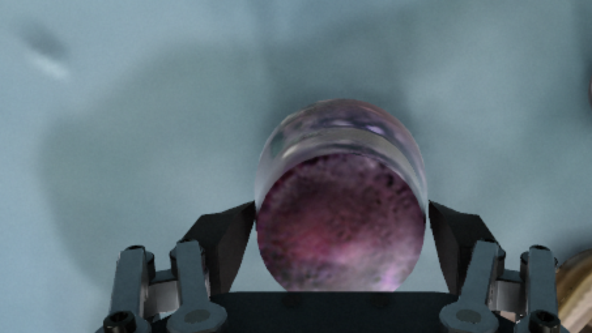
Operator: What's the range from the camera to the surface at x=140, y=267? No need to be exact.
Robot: ~0.11 m
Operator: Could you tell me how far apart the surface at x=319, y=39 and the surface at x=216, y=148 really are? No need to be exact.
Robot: ~0.08 m
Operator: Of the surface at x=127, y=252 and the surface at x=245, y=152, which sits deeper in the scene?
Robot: The surface at x=245, y=152
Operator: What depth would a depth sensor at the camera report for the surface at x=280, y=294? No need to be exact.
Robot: ~0.11 m
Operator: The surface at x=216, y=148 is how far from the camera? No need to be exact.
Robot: ~0.25 m
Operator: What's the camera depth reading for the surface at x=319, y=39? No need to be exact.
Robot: ~0.23 m
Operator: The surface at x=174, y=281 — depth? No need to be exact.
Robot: ~0.14 m
